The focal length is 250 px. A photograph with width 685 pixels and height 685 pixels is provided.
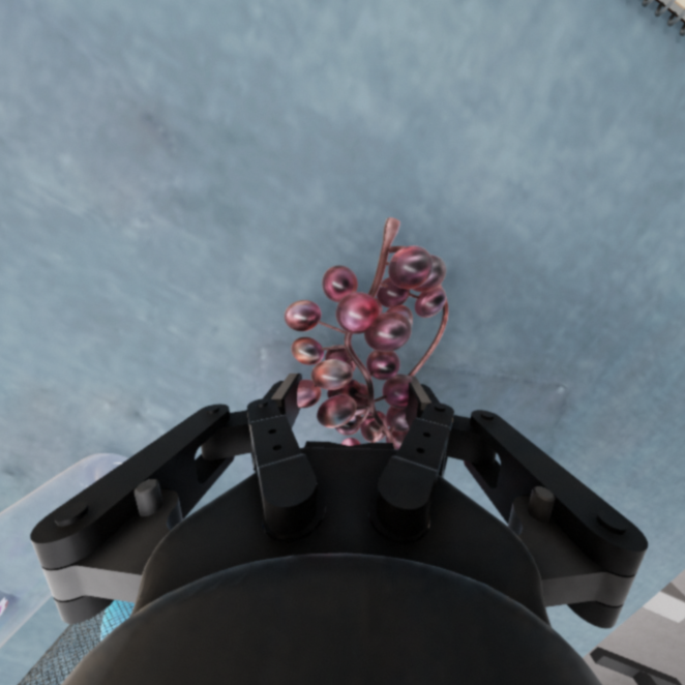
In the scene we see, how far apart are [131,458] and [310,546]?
0.063 metres

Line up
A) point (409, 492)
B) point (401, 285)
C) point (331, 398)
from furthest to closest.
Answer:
point (331, 398) → point (401, 285) → point (409, 492)

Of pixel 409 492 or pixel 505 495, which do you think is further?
pixel 505 495

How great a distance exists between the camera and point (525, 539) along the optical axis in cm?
5.9

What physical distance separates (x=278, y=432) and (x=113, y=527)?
42 millimetres

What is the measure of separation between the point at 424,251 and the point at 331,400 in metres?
0.088

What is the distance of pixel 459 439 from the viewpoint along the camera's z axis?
0.330 feet

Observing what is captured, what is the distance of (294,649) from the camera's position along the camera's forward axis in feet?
0.067

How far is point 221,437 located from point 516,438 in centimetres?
11.4

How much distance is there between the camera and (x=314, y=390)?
5.72 inches

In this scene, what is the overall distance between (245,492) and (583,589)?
83 millimetres

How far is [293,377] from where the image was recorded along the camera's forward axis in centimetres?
14.5

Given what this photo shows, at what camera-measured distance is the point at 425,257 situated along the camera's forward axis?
107 millimetres

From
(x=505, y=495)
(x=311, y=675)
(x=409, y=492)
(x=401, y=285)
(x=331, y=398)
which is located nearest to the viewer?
(x=311, y=675)

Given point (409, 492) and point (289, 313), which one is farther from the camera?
point (289, 313)

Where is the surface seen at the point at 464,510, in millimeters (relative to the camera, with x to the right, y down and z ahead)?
(31, 41, 60)

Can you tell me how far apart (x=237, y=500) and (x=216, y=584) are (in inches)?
1.69

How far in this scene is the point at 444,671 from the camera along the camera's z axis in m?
0.019

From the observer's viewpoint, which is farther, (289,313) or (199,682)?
(289,313)

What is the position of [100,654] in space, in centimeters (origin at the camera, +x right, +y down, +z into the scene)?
(-2.4, 3.1, 2.7)

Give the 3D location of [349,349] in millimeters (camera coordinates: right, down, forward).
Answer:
(6, 1, 132)

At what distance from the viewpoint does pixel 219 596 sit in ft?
0.084

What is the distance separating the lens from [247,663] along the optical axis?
0.020 metres
